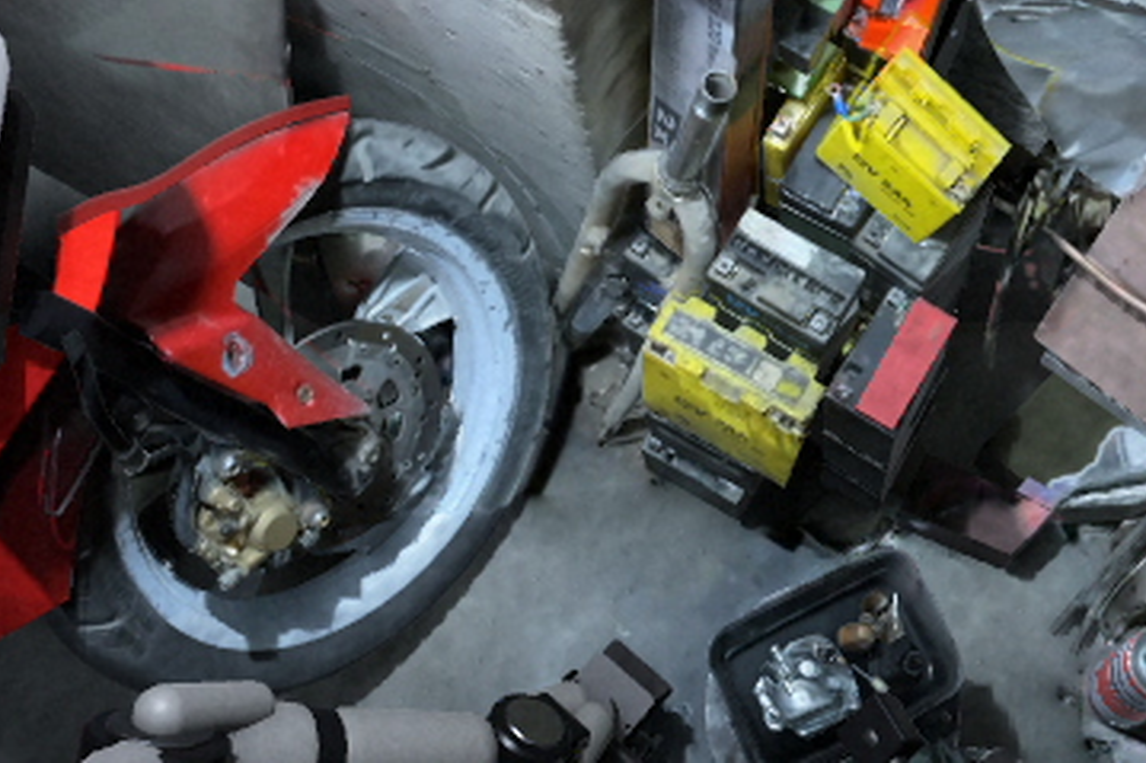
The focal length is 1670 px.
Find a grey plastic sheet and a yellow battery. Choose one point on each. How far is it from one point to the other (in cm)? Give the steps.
Grey plastic sheet: pixel (1058, 52), depth ≈ 131.3 cm
Yellow battery: pixel (914, 148), depth ≈ 124.8 cm
Offset in the image plane ≈ 14.2 cm
Depth offset = 131.3 − 124.8 = 6.5 cm
Total distance = √(offset in the image plane² + depth offset²) = √(14.2² + 6.5²) = 15.6 cm
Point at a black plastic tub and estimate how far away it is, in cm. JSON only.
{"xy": [821, 608], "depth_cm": 128.3}
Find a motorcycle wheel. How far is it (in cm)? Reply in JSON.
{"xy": [480, 253], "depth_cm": 142.1}
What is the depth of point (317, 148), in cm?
125.6
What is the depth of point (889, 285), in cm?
134.9
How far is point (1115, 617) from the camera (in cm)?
151.6
